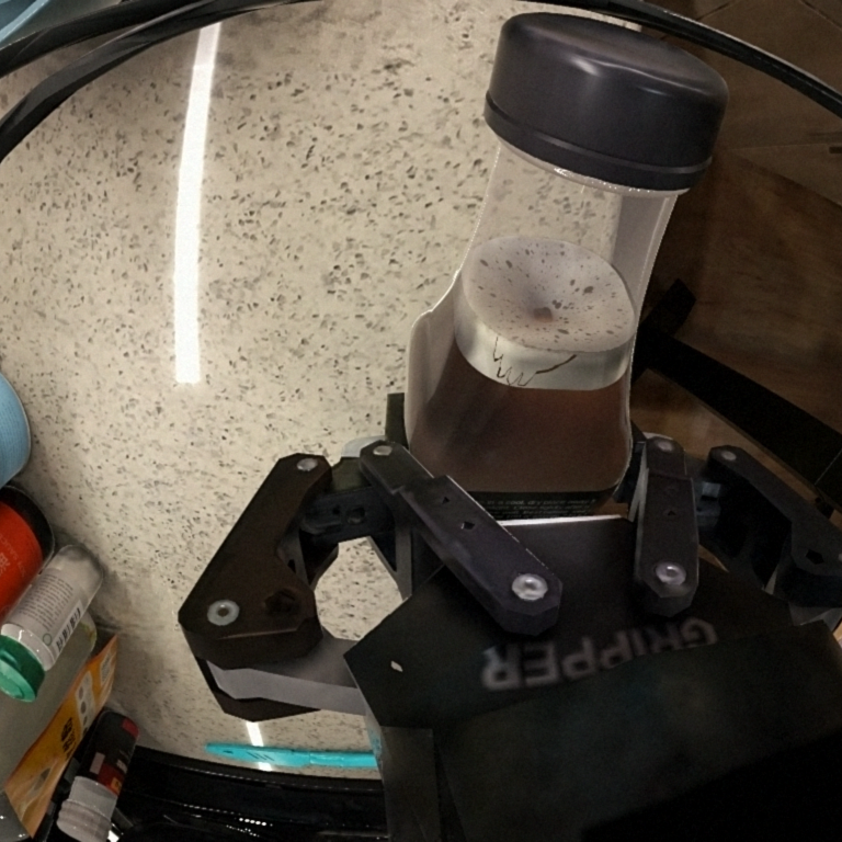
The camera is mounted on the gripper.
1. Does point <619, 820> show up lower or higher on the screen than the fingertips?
In the frame, point <619, 820> appears lower than the fingertips.
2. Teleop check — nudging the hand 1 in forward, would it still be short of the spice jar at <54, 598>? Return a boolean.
false
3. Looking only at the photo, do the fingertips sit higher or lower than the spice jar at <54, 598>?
The fingertips are higher in the photo.
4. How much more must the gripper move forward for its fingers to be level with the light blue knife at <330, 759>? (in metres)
The light blue knife at <330, 759>: 0.051 m.
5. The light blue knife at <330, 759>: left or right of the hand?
I'm going with left.
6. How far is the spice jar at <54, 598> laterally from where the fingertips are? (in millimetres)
For the spice jar at <54, 598>: 256 mm left.
